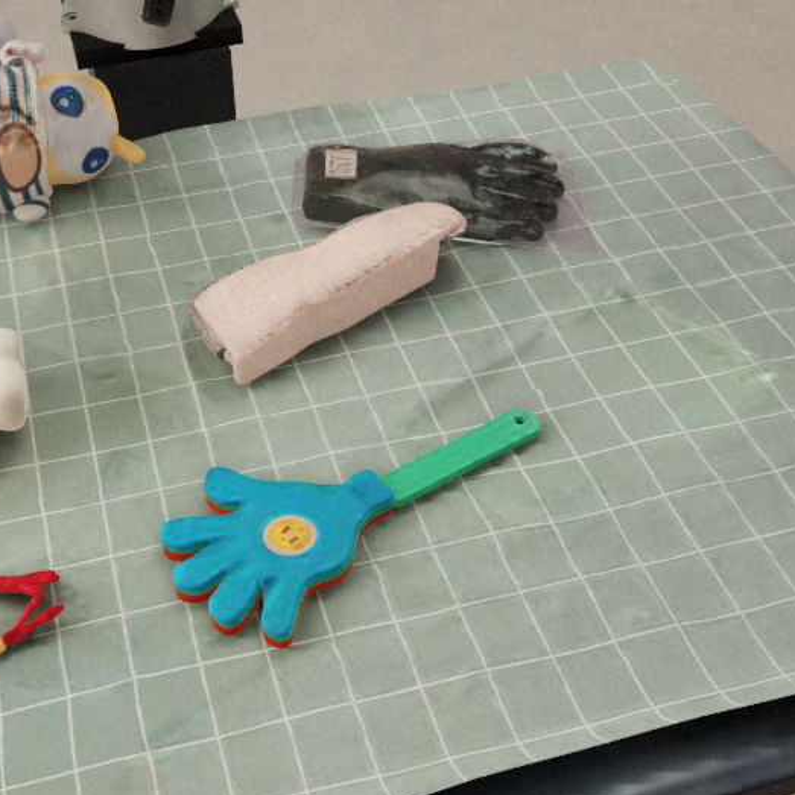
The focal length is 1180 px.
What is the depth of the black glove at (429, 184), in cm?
97.2
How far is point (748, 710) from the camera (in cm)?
64.7
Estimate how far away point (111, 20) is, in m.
1.169
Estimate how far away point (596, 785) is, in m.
0.615
